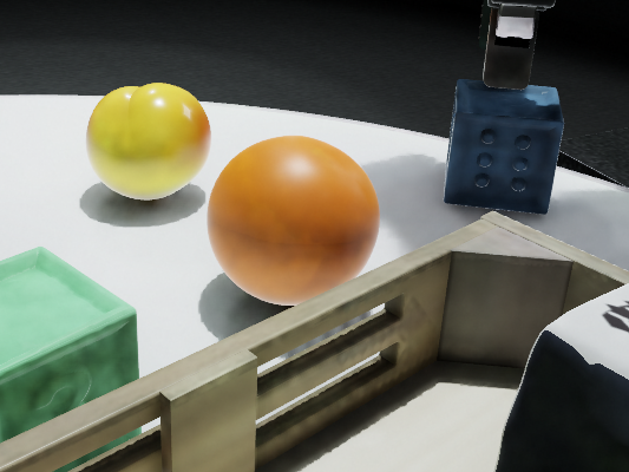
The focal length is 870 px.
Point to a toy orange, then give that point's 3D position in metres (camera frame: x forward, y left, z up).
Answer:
(299, 200), at (0.330, 0.006, 0.014)

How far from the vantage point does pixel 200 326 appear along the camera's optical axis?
14.02 inches

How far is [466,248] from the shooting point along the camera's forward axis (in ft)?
1.04

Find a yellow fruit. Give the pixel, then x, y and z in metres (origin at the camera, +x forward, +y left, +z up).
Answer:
[141,136], at (0.414, 0.083, 0.048)

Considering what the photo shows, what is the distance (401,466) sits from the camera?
0.942ft

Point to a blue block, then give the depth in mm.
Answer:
(504, 151), 451 mm

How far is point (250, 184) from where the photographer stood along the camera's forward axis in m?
0.34

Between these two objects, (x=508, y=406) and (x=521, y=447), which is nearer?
(x=521, y=447)

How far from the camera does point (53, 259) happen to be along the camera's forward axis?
29.1 cm

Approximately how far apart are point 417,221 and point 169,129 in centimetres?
13.4

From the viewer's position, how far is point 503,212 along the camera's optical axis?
463 millimetres

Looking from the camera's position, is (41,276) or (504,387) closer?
(41,276)

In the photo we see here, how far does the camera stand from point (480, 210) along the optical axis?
0.46 meters

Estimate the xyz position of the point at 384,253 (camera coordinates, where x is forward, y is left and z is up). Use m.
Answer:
(0.418, -0.033, -0.008)

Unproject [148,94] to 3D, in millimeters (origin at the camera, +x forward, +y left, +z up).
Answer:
(422, 81, 69)

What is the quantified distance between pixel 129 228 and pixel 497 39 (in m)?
0.20

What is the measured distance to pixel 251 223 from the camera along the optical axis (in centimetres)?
33.2

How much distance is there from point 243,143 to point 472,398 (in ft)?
0.84

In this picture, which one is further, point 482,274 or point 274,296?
point 274,296

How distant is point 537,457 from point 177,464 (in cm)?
9.8
